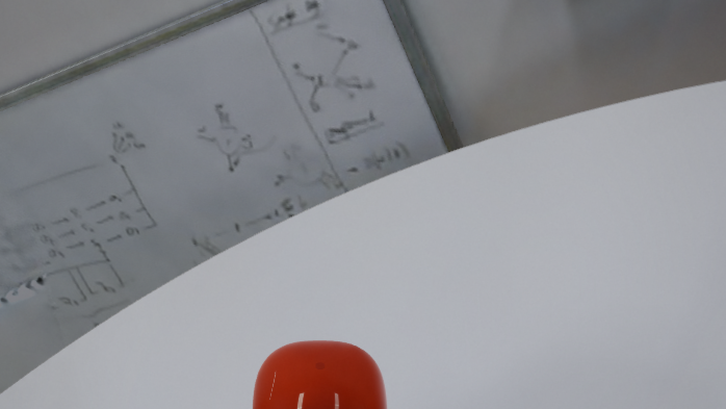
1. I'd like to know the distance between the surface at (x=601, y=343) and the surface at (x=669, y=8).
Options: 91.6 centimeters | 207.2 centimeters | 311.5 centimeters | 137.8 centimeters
91.6 centimeters
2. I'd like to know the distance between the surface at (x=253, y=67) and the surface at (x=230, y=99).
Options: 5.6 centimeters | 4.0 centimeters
5.6 centimeters
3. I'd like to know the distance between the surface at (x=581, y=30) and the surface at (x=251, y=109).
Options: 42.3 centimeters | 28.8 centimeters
42.3 centimeters
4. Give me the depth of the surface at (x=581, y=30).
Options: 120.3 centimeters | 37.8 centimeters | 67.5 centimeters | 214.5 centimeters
120.3 centimeters
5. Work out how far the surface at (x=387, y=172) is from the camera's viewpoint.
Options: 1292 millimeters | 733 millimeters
1292 millimeters
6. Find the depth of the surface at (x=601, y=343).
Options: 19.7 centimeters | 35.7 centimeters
35.7 centimeters
